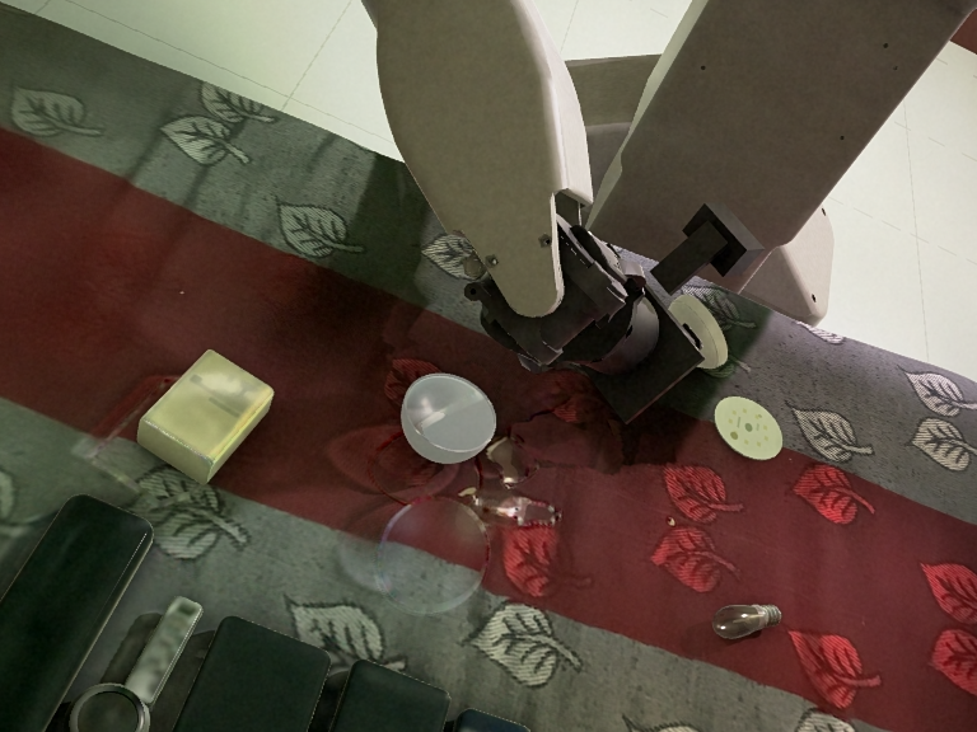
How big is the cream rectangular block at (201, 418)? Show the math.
True span: about 7.0 cm
Opposite edges: (165, 461), (243, 369)
Span in the image = sqrt((243 - 165)^2 + (461 - 369)^2) = 121 px
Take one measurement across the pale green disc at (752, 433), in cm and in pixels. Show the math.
True span: about 5.6 cm
Opposite edges: (721, 401), (775, 456)
Span in the image = sqrt((775 - 721)^2 + (456 - 401)^2) = 77 px
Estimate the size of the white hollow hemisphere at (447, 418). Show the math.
True span: about 6.0 cm
Opposite edges: (412, 383), (479, 450)
Span in the image = sqrt((479 - 412)^2 + (450 - 383)^2) = 95 px
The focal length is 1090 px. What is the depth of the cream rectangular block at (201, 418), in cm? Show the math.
Distance = focal length * true span / span in the image = 1090 * 7.0 / 121 = 63.1 cm
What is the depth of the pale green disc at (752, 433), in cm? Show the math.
Distance = focal length * true span / span in the image = 1090 * 5.6 / 77 = 79.3 cm
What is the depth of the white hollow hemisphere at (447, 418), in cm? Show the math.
Distance = focal length * true span / span in the image = 1090 * 6.0 / 95 = 68.8 cm
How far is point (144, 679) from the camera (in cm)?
53.0
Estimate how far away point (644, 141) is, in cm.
100.8
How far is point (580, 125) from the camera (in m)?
0.618
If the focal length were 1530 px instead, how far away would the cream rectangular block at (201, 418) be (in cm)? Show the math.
Distance = focal length * true span / span in the image = 1530 * 7.0 / 121 = 88.5 cm
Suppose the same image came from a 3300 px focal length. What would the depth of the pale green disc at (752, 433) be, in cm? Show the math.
Distance = focal length * true span / span in the image = 3300 * 5.6 / 77 = 240.0 cm
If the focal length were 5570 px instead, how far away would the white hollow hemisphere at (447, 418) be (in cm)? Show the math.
Distance = focal length * true span / span in the image = 5570 * 6.0 / 95 = 351.8 cm
